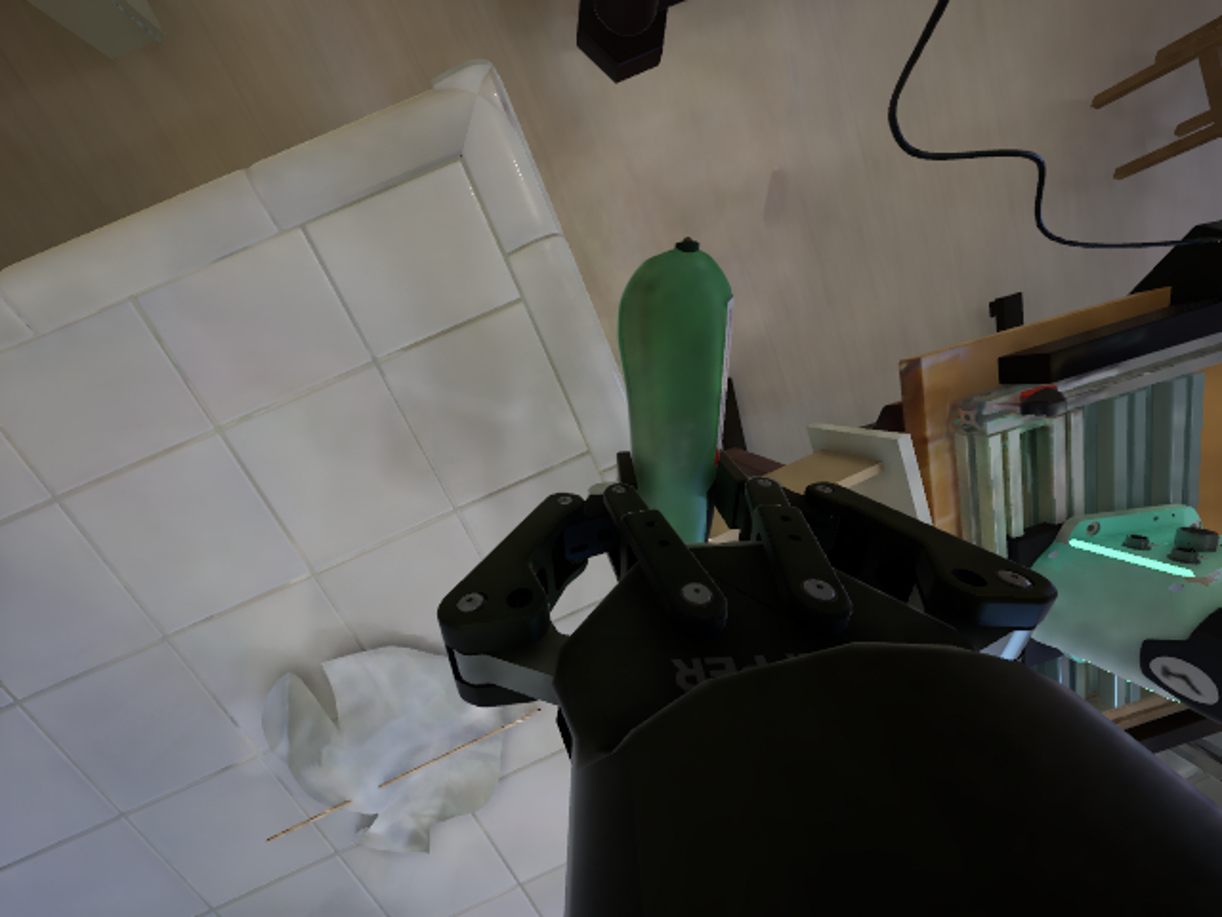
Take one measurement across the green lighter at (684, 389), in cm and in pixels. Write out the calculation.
True size ≈ 3.8 cm
Edges: (626, 389), (725, 389)
Apparent size = 725 - 626 = 99 px
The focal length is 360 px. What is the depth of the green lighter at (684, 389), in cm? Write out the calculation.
Depth = focal length × true size / apparent size = 360 × 3.8 / 99 = 13.8 cm
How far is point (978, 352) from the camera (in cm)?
40.4
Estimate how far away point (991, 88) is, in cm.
112.4
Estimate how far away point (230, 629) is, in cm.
25.7
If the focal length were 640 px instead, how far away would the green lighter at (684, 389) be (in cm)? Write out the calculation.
Depth = focal length × true size / apparent size = 640 × 3.8 / 99 = 24.6 cm
